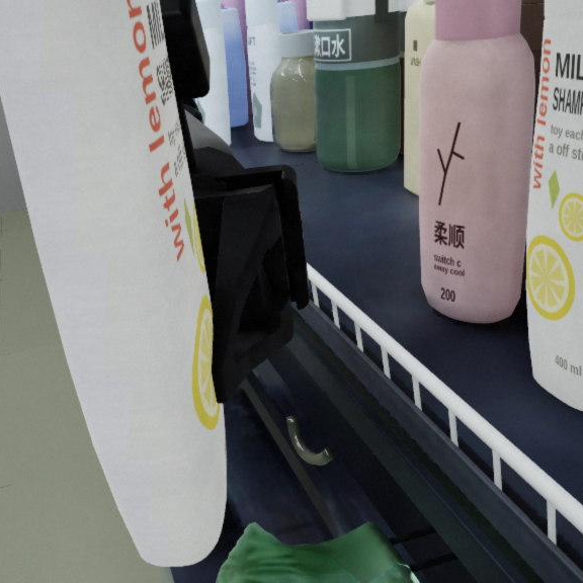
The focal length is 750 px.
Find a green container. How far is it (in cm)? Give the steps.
Position in the image: (372, 54)
Endpoints: (356, 16), (359, 171)
Size in pixels = sqrt((359 - 356)^2 + (171 - 16)^2) = 155 px
Real size: about 14.6 cm
Depth = focal length * real size / size in pixels = 750 * 14.6 / 155 = 70.6 cm
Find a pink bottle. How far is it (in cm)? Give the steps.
Position in the image: (476, 184)
Endpoints: (477, 40), (477, 322)
Size in pixels = 322 - 40 = 282 px
Real size: about 14.8 cm
Depth = focal length * real size / size in pixels = 750 * 14.8 / 282 = 39.4 cm
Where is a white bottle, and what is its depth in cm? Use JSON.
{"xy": [575, 223], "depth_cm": 30.0}
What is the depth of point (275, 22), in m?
0.89
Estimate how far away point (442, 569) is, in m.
1.11
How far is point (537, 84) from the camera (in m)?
0.40
